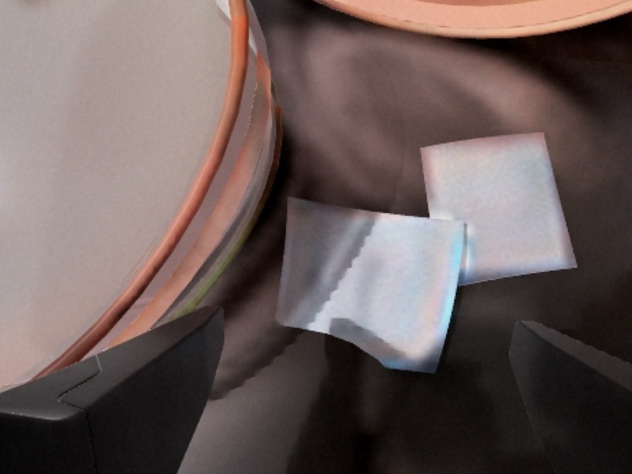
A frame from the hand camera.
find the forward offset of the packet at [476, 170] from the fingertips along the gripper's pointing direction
60mm in the pointing direction.
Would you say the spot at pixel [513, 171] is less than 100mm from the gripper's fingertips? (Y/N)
Y
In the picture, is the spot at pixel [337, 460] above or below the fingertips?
In the picture, the spot at pixel [337, 460] is below the fingertips.
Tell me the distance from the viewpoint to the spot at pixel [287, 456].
It's 144mm away.
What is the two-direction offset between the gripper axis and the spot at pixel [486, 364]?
Just 41mm to the right and 28mm down.
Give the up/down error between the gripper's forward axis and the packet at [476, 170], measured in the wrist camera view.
Nudge it 30mm up.
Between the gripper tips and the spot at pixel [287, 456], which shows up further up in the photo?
In the photo, the gripper tips appear further up.
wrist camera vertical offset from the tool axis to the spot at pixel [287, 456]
The spot at pixel [287, 456] is 54mm down.
